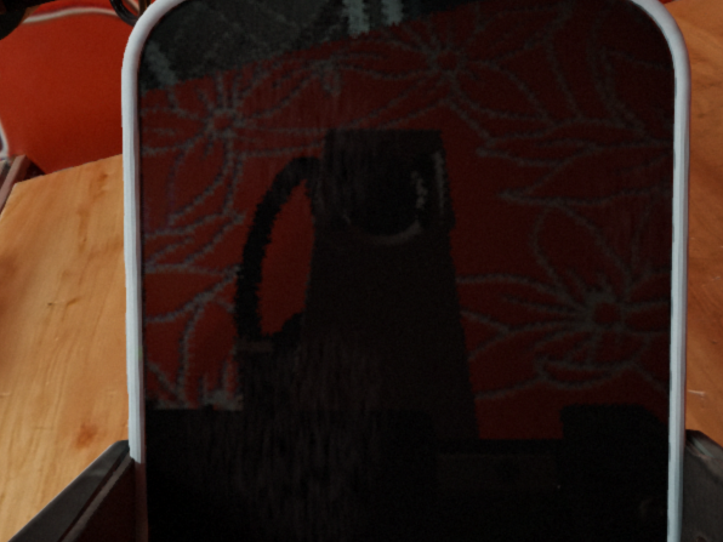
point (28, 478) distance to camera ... 38.2 cm
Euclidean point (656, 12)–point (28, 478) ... 38.0 cm
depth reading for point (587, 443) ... 10.0 cm
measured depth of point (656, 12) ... 9.6 cm
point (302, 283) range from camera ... 9.9 cm
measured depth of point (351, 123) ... 9.7 cm
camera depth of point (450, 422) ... 10.0 cm
